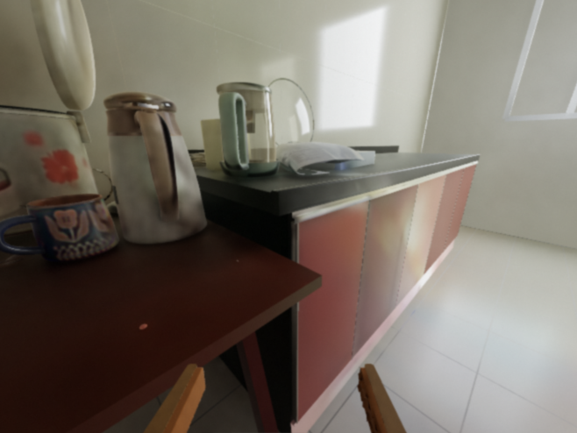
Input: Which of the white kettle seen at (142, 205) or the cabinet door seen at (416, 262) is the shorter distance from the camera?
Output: the white kettle
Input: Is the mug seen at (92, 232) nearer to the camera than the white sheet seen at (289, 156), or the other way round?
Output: the mug
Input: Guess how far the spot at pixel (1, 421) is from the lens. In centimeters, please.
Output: 15.1 cm
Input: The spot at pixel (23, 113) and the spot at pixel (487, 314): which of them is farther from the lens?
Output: the spot at pixel (487, 314)
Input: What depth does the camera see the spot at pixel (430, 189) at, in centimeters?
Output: 97.2 cm
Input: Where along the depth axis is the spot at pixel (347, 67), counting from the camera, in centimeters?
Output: 136.1 cm
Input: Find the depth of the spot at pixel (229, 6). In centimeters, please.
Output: 85.4 cm
